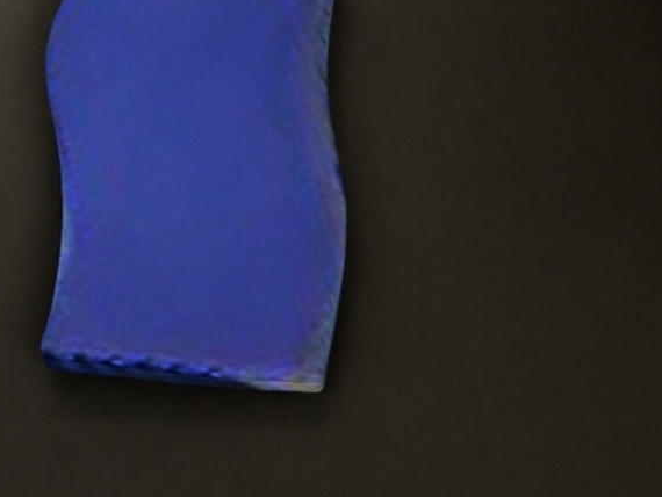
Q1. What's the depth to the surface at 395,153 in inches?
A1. 29.8 inches

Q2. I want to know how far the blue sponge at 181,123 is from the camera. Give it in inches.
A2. 29.2 inches

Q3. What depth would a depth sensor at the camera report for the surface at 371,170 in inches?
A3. 29.8 inches

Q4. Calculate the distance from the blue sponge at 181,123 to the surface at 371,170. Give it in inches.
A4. 2.1 inches

